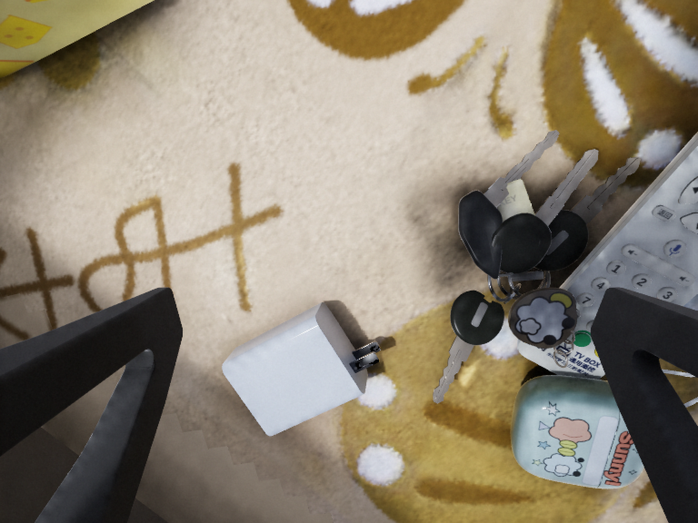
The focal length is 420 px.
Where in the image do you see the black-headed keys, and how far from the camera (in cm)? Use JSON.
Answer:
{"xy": [526, 242], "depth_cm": 20.3}

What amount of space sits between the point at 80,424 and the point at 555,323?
30.5cm

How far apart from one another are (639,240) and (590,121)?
2.41 inches

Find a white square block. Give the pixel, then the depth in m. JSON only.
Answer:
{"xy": [302, 385], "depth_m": 0.224}

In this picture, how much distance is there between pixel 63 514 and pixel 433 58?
21.1 centimetres

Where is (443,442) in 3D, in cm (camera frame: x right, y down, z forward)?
(5.6, 10.7, 24.8)

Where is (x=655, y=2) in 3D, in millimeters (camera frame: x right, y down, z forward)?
(131, -111, 180)

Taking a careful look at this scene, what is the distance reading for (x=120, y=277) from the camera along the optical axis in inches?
10.22

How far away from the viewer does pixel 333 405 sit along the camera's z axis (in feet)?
0.74

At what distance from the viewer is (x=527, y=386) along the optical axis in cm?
21.3

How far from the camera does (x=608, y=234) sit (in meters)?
0.18

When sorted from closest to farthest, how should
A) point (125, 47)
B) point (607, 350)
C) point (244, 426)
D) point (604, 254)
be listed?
point (607, 350), point (604, 254), point (125, 47), point (244, 426)

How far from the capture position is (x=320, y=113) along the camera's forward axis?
0.733 feet

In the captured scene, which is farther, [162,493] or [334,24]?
[162,493]

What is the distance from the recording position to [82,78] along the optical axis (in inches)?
9.46

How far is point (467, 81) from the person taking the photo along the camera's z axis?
19.8 cm

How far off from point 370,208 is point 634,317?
5.78 inches

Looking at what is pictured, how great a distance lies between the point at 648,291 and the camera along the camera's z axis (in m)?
0.18

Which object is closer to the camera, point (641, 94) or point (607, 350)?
point (607, 350)
